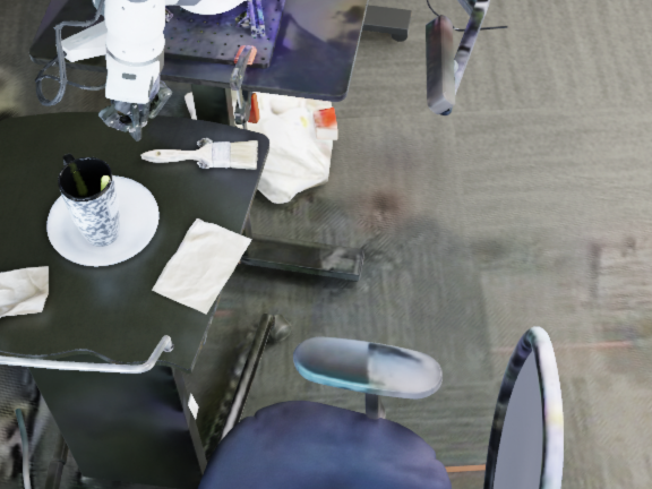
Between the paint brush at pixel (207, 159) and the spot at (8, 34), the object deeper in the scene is the spot at (8, 34).
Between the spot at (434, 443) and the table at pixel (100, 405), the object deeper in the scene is the spot at (434, 443).
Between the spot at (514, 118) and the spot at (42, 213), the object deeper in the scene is the spot at (514, 118).
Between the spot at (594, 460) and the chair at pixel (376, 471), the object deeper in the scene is the spot at (594, 460).
